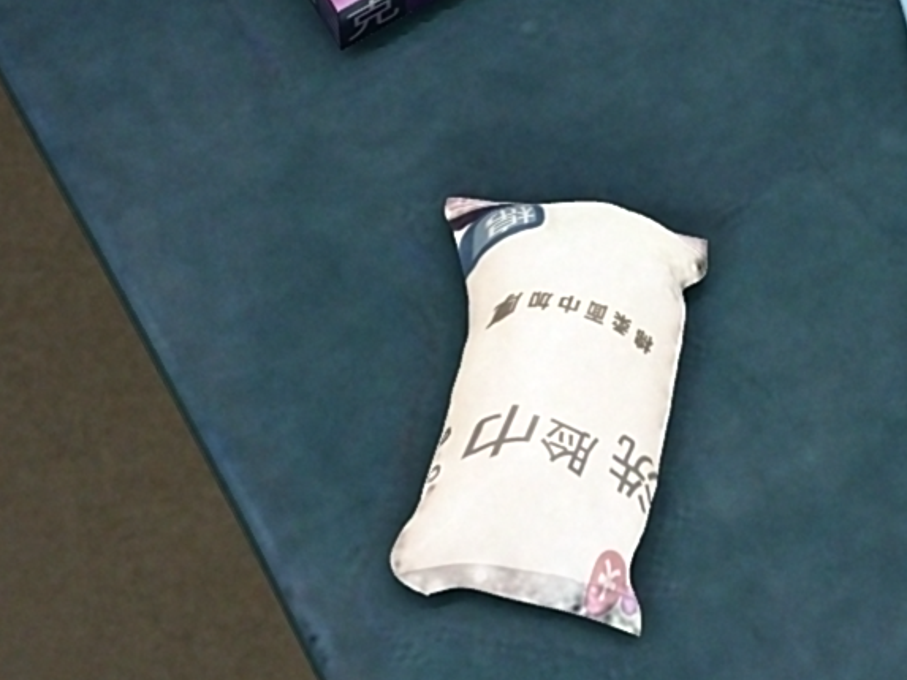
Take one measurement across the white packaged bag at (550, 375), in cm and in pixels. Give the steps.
Real size ≈ 17.9 cm
Opposite edges: (509, 599), (582, 202)
Size in the image = √((582 − 509)² + (599 − 202)²) = 404 px
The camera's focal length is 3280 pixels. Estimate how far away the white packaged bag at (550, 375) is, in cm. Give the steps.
Distance = focal length × real size ÷ size in the image = 3280 × 17.9 ÷ 404 = 145.3 cm
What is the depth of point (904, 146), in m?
1.497
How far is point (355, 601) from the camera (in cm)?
139.8
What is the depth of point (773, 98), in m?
1.503
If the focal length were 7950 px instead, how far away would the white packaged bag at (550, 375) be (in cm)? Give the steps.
Distance = focal length × real size ÷ size in the image = 7950 × 17.9 ÷ 404 = 352.2 cm
